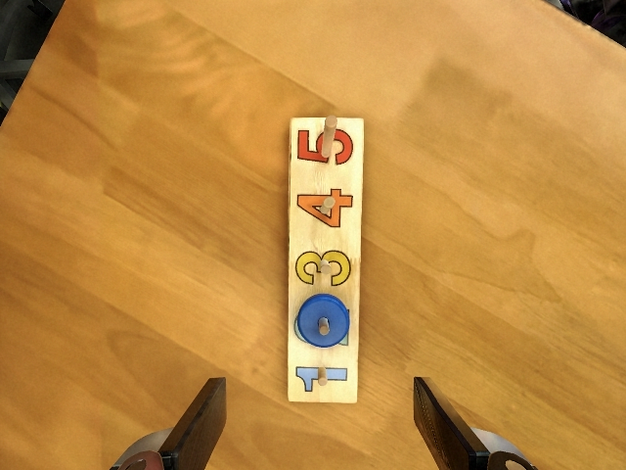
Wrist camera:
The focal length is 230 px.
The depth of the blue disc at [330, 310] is 6.6 in.
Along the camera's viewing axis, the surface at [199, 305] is 7.5 in out.
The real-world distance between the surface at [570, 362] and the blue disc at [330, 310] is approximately 8.0 in.
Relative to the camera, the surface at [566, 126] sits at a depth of 7.1 in.
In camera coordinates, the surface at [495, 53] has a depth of 7.1 in.
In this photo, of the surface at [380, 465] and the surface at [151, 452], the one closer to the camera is the surface at [151, 452].
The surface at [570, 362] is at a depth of 7.4 in.
